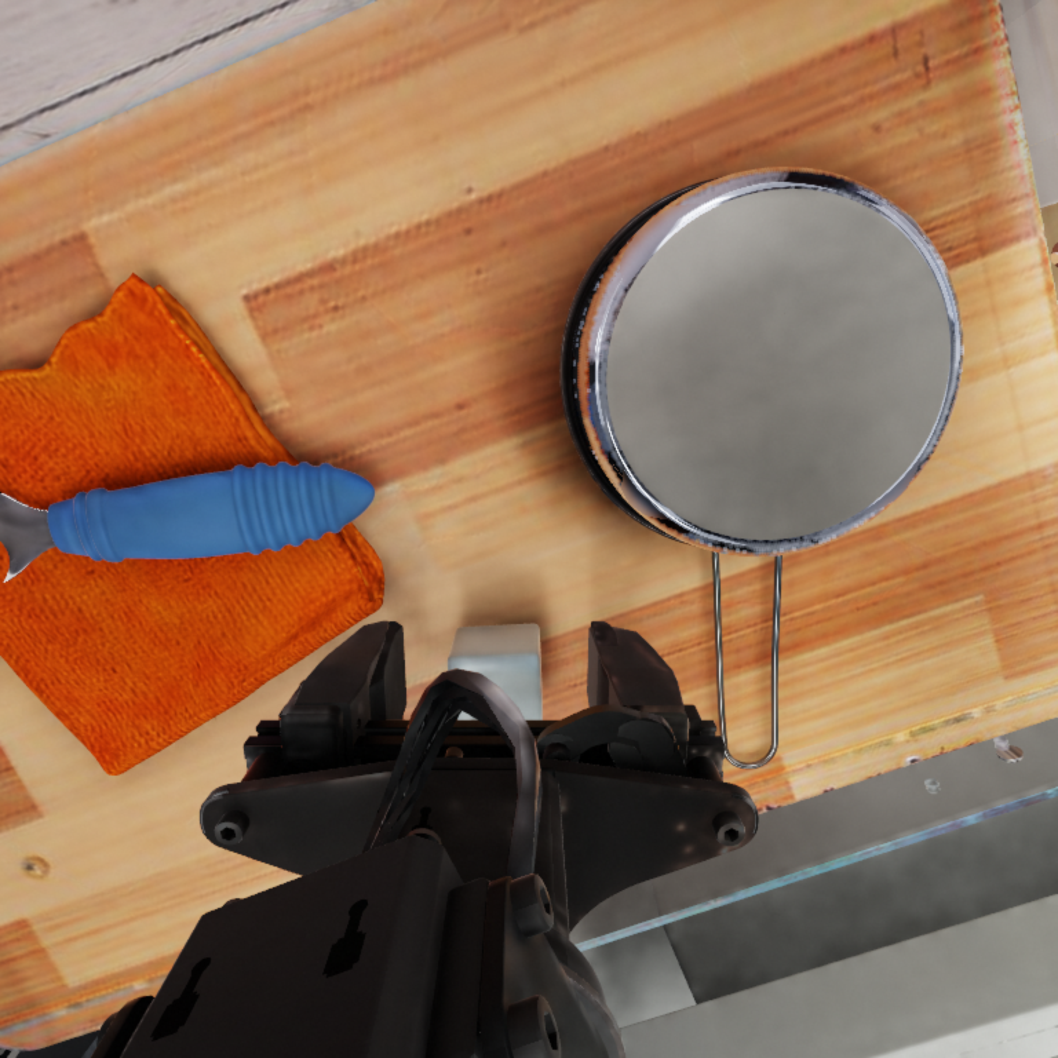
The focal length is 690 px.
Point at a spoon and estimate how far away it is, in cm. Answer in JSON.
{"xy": [266, 521], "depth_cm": 17.8}
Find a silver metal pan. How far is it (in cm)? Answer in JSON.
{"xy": [736, 362], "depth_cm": 15.6}
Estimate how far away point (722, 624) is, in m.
0.20
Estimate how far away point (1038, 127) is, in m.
0.17
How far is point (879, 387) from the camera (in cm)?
15.7
